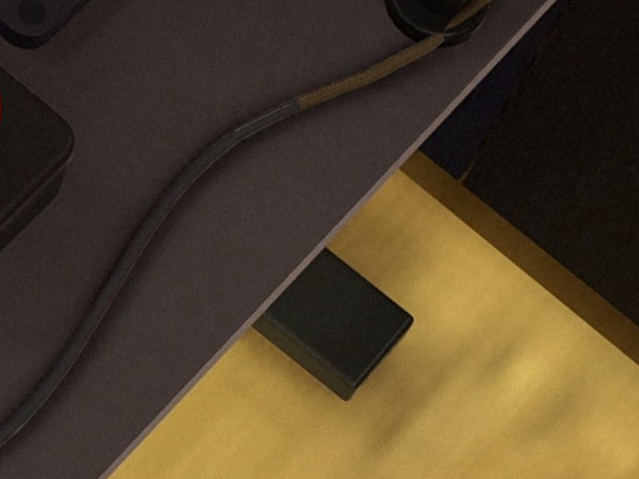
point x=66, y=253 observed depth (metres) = 1.40
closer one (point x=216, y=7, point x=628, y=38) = point x=216, y=7
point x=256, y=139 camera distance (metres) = 1.45
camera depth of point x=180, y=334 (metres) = 1.39
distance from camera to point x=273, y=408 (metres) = 2.35
